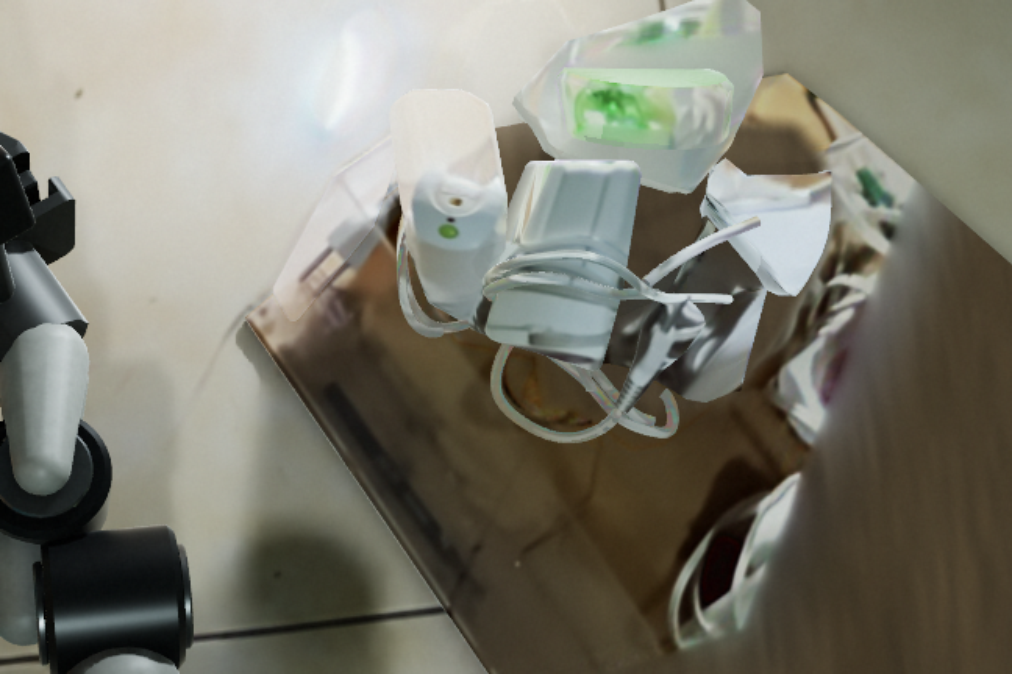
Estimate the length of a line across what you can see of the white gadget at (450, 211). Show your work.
True size ≈ 5.5 cm
Opposite edges: (403, 214), (507, 209)
Apparent size = √((507 − 403)² + (214 − 209)²) = 104 px
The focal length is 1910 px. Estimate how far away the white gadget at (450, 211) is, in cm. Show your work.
Distance = focal length × true size / apparent size = 1910 × 5.5 / 104 = 101.0 cm
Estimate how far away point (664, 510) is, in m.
1.102
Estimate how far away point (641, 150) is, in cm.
106.5
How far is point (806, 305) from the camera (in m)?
1.143
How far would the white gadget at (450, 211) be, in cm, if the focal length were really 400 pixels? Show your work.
Distance = focal length × true size / apparent size = 400 × 5.5 / 104 = 21.2 cm
